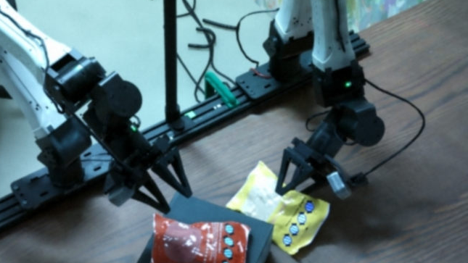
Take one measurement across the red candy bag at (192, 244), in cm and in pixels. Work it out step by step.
True span ≈ 15.3 cm
Opposite edges: (153, 240), (245, 251)
Span in the image = √((245 − 153)² + (251 − 240)²) = 93 px
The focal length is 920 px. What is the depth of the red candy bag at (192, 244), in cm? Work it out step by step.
Distance from the camera = focal length × true span ÷ span in the image = 920 × 15.3 ÷ 93 = 151.4 cm
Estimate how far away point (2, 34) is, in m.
1.475
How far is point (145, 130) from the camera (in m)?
1.803
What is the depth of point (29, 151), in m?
2.750
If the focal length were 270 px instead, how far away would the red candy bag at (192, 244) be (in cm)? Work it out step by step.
Distance from the camera = focal length × true span ÷ span in the image = 270 × 15.3 ÷ 93 = 44.4 cm
